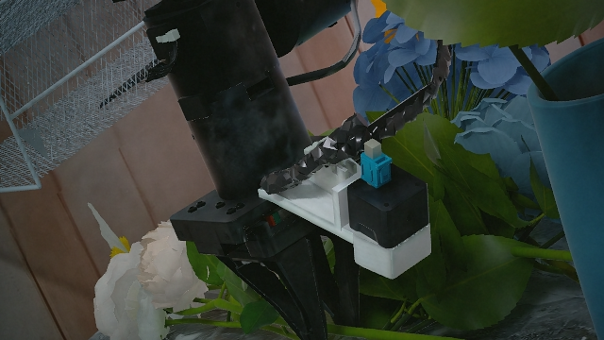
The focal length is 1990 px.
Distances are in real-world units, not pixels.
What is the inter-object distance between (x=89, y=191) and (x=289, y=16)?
0.43 metres

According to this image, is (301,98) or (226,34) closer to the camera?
(226,34)

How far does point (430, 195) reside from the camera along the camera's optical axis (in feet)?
3.78

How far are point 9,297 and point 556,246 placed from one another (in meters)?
0.42

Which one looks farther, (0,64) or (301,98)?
(301,98)

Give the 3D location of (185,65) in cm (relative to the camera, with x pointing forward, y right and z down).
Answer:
(103.5, -6.0, -5.4)

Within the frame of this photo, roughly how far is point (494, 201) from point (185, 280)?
235mm

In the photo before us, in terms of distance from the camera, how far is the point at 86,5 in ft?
4.73

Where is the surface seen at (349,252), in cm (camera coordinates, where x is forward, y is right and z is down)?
(108.0, 2.6, 4.5)

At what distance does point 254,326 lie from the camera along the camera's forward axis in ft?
3.72

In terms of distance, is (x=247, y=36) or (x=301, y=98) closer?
(x=247, y=36)

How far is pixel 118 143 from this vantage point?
1489 millimetres

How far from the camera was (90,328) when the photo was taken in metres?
1.44

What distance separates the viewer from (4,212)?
4.586 ft

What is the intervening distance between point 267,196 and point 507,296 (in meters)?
0.15

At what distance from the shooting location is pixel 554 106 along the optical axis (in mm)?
699

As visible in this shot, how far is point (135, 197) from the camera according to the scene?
58.87 inches
